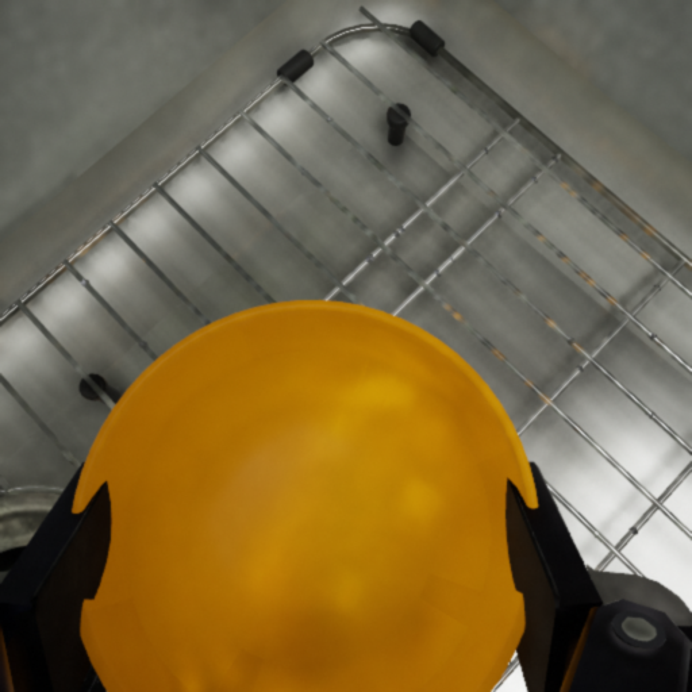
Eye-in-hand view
What distance separates the sink rack at (300, 60) from the camera? (in inches)
approx. 13.5 inches
What's the camera depth reading for the spot at (649, 222)? (in inches)
approx. 13.3 inches
Which of the spot at (161, 318) and the spot at (452, 485) is at the greater distance from the camera?
the spot at (161, 318)
